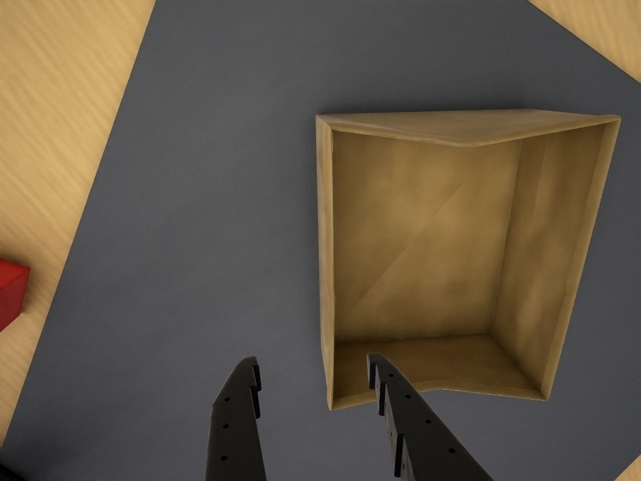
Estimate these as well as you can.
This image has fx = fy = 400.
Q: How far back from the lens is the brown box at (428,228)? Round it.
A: 8 inches
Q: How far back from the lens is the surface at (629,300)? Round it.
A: 9 inches
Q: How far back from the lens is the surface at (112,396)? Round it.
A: 9 inches
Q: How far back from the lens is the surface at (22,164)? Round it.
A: 7 inches
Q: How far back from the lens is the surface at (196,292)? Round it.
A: 8 inches
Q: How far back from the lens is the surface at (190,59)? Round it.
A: 7 inches
